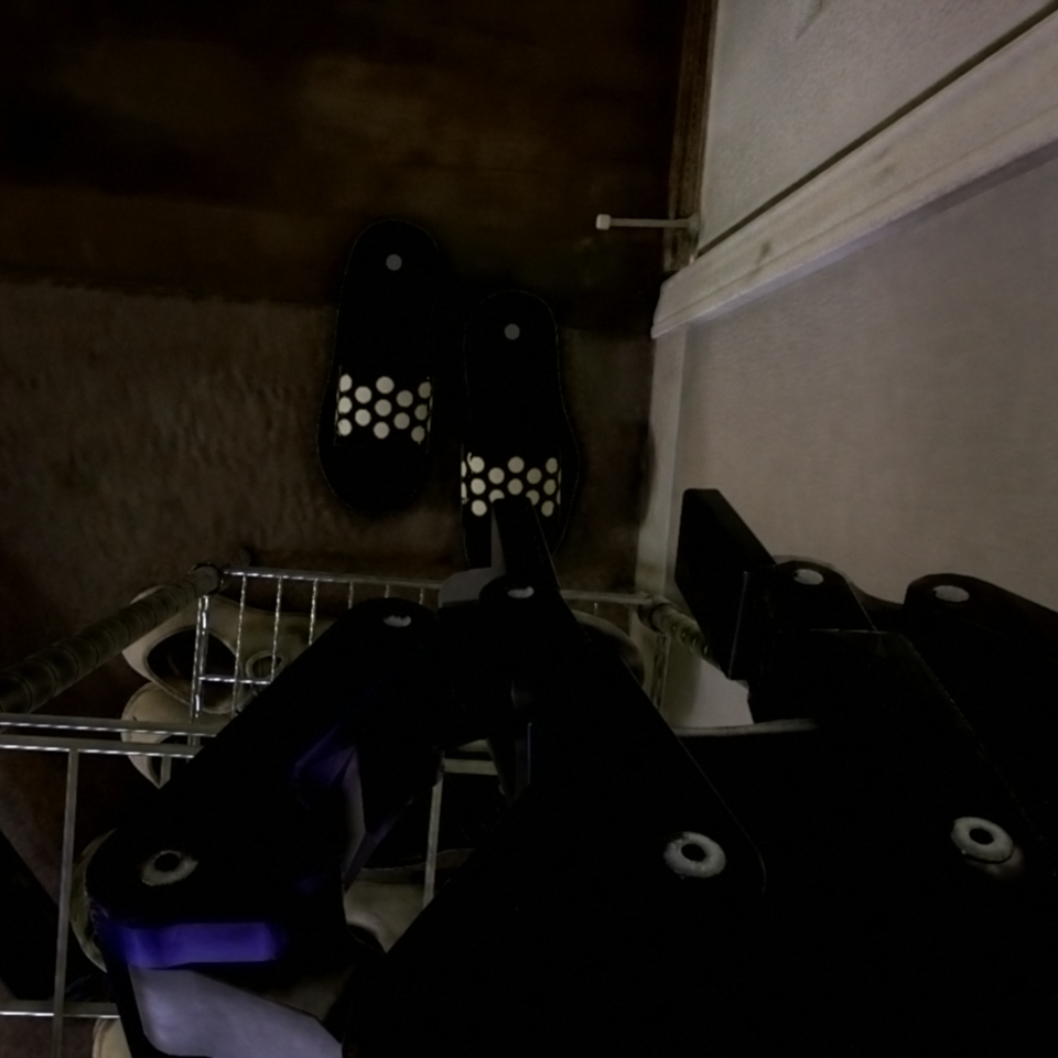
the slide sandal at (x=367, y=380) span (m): 0.284
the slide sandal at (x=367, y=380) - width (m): 0.091
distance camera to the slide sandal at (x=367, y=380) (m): 0.791
